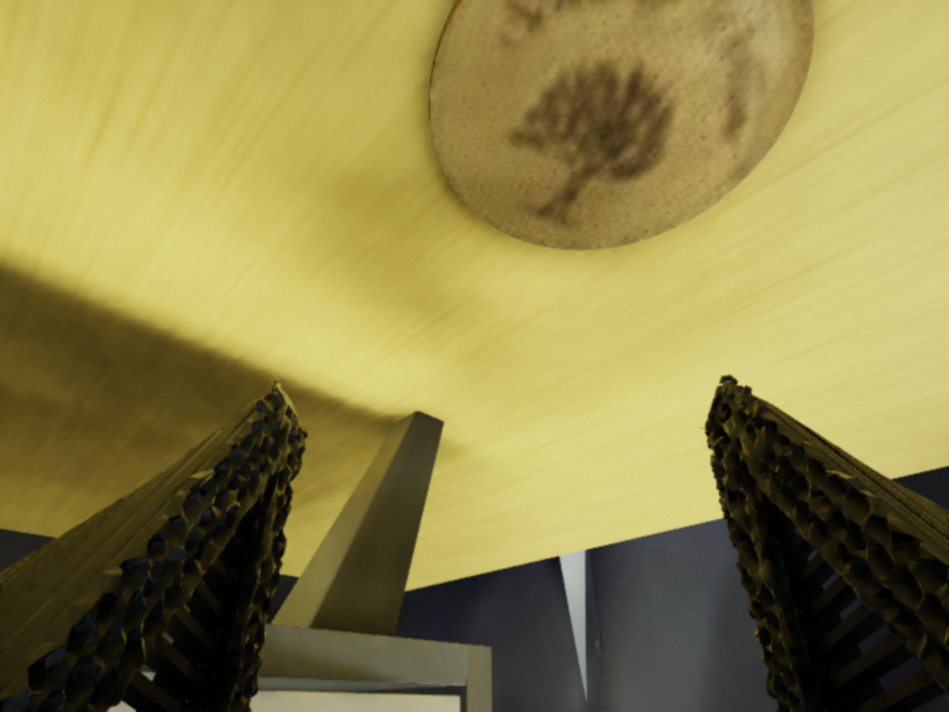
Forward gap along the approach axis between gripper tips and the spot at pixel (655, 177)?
8 centimetres
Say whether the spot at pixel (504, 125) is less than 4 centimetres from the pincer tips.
no
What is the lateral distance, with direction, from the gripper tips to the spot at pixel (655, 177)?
5 centimetres right
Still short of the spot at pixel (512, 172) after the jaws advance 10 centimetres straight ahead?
no
